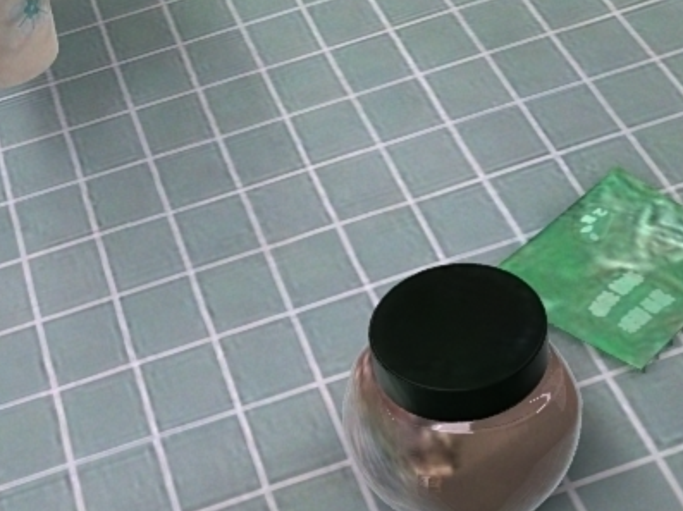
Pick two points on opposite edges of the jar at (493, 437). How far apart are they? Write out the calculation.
True size: about 9.1 cm
Endpoints: (345, 439), (579, 437)
Size in pixels = sqrt((579 - 345)^2 + (439 - 437)^2) = 234 px
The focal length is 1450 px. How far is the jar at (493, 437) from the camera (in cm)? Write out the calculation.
Depth = focal length * true size / size in pixels = 1450 * 9.1 / 234 = 56.4 cm
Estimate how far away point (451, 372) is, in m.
0.509
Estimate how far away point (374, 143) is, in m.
0.741
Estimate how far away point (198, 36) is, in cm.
83.4
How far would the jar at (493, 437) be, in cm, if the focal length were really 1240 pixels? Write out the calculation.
Depth = focal length * true size / size in pixels = 1240 * 9.1 / 234 = 48.2 cm
